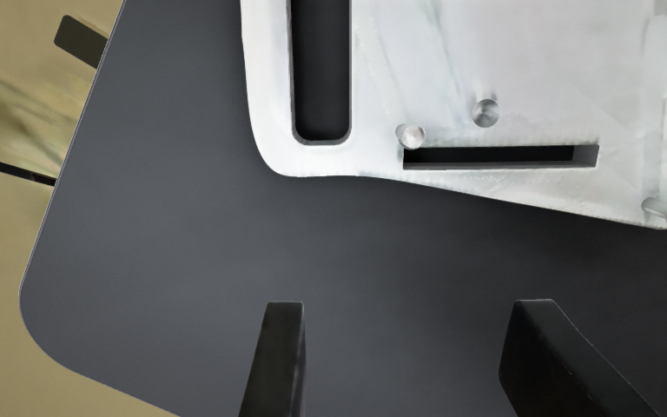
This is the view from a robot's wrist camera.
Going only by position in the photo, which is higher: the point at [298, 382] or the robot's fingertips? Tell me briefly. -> In the photo, the robot's fingertips appear higher than the point at [298, 382].
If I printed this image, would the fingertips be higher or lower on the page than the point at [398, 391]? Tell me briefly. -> The fingertips are higher in the image.
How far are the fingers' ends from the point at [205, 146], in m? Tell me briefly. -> Approximately 0.157 m.
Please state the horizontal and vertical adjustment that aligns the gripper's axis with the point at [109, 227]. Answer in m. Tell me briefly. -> Shift 0.142 m to the left and 0.034 m down.
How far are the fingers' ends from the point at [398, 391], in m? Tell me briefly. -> Approximately 0.192 m.
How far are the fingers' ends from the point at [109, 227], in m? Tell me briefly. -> Approximately 0.194 m.
